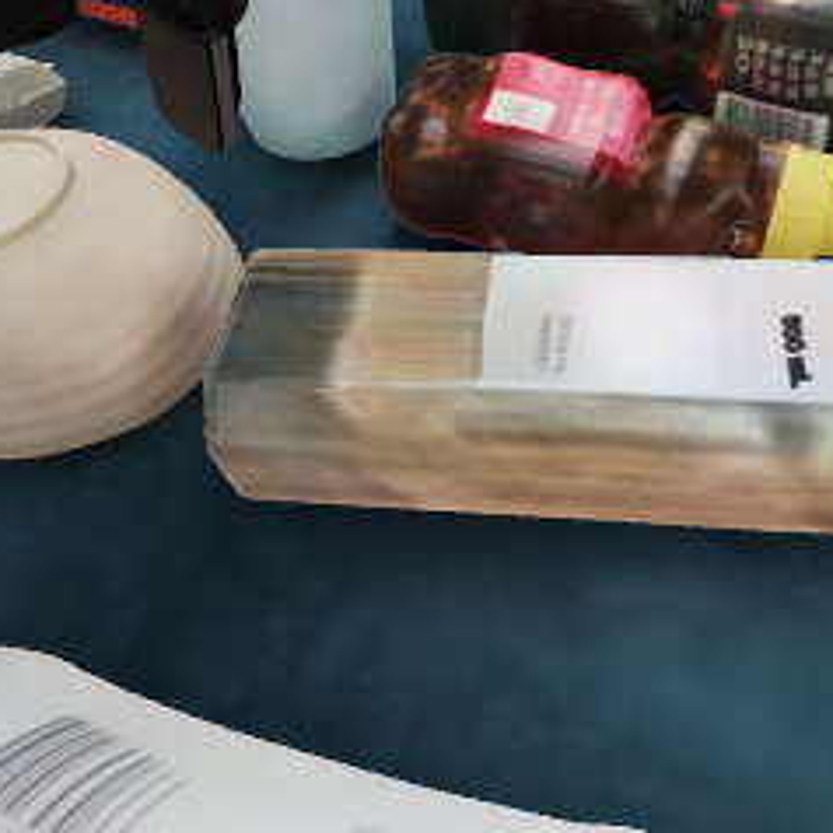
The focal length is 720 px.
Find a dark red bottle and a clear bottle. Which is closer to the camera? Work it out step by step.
Dark red bottle: at (701, 183), depth ≈ 21.2 cm
Clear bottle: at (670, 414), depth ≈ 15.7 cm
Depths: 15.7 < 21.2
Closer: clear bottle
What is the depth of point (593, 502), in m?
0.17
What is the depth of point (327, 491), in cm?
18.0
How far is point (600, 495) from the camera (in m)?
0.17
